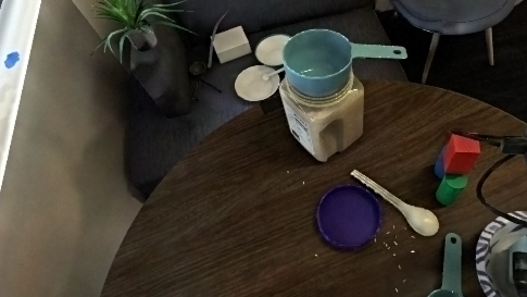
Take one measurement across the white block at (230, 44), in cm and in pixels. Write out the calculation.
Real span ~ 14.1 cm
Edges: (215, 50), (246, 38)
Span in pixels = sqrt((246 - 215)**2 + (50 - 38)**2) = 33 px
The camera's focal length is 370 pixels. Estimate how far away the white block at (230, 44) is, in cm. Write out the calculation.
Depth = focal length * real span / span in pixels = 370 * 14.1 / 33 = 158.1 cm
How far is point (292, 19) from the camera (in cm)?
166.6
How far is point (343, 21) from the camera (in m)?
1.653
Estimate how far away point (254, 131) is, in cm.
64.3
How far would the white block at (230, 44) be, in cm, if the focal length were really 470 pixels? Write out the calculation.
Depth = focal length * real span / span in pixels = 470 * 14.1 / 33 = 200.8 cm
